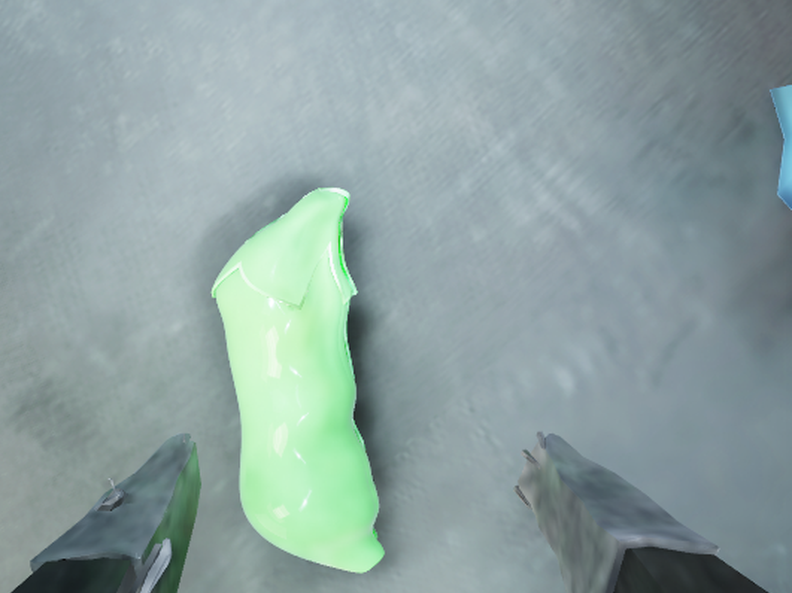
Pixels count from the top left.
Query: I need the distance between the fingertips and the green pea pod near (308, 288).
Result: 3.8 cm
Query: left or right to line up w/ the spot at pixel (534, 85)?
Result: right
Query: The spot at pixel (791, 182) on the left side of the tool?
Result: no
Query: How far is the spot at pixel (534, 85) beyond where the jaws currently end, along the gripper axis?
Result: 9.0 cm
